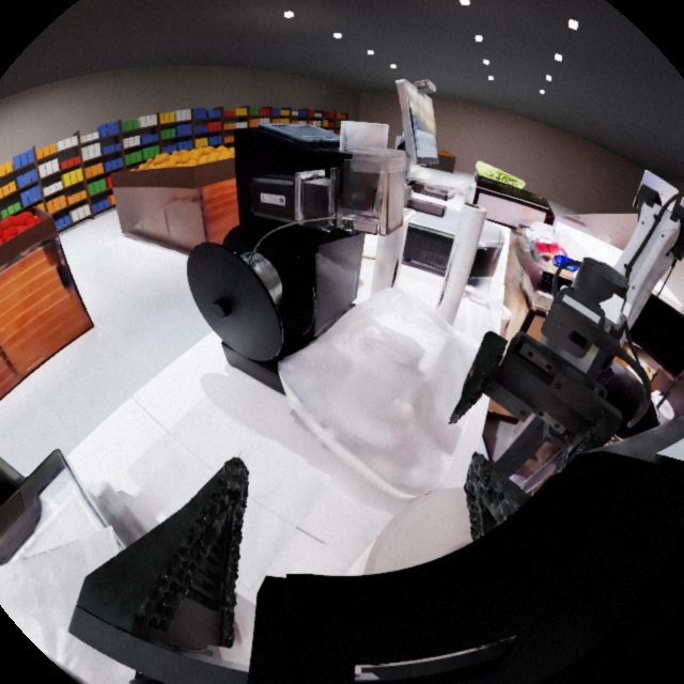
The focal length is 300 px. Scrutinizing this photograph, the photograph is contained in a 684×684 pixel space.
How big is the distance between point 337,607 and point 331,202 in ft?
1.007

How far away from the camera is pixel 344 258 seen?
1.595 ft

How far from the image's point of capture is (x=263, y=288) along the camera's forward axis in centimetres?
36.3

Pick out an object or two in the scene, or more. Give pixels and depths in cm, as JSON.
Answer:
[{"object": "thin white roll", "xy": [450, 295], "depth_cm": 62.8}, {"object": "thin rectangular panel", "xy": [415, 126], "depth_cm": 70.1}, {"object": "black packaging machine", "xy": [280, 195], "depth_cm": 30.7}]

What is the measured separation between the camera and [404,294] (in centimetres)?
62.1

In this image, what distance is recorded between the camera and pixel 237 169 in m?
0.381

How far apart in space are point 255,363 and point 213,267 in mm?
184

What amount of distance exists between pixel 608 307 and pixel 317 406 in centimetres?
37.5

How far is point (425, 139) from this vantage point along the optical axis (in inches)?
31.57

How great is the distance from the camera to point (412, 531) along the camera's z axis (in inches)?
5.16

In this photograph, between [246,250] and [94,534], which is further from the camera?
[246,250]

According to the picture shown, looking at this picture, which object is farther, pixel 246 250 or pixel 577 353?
pixel 246 250

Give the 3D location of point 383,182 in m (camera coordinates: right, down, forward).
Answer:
(0.039, -0.151, 0.251)

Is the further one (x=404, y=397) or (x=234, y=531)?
(x=404, y=397)

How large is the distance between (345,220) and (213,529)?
292 mm

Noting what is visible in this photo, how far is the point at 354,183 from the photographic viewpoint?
0.264 m

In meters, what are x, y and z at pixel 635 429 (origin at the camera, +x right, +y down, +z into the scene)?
(0.795, 0.236, 0.499)

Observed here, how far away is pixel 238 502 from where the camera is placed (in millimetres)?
98
